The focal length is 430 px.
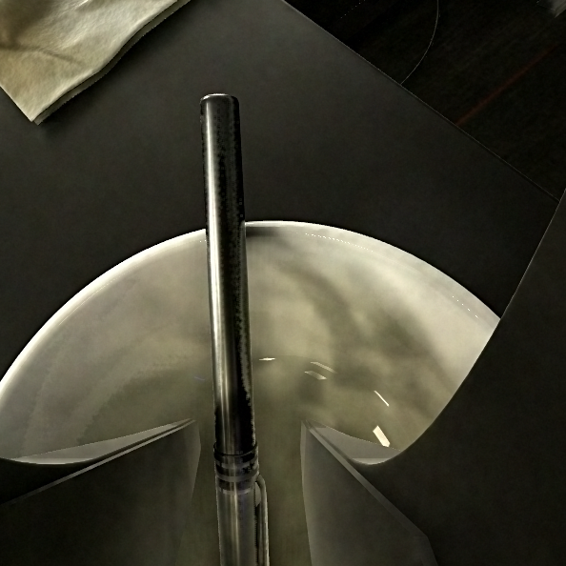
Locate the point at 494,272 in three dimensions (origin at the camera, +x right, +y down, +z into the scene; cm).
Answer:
(7.7, -0.4, 16.0)

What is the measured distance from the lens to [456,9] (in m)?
1.099

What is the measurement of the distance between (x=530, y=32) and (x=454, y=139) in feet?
3.771

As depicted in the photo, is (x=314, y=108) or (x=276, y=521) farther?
(x=314, y=108)

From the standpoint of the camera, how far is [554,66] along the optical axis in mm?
1006

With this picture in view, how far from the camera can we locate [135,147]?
20.0 centimetres

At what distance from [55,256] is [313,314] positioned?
12.3 cm

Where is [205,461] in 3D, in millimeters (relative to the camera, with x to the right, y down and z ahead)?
(-25, 58, 142)

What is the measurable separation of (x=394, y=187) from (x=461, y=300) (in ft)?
0.309

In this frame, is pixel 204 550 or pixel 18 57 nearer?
pixel 204 550

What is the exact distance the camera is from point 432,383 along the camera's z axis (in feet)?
0.389

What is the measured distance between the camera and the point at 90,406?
0.399ft

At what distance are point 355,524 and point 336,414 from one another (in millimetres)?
92

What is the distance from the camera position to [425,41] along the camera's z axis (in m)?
1.077

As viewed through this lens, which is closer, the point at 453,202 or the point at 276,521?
the point at 276,521

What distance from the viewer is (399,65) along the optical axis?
106.3 centimetres

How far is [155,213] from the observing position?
0.613 ft
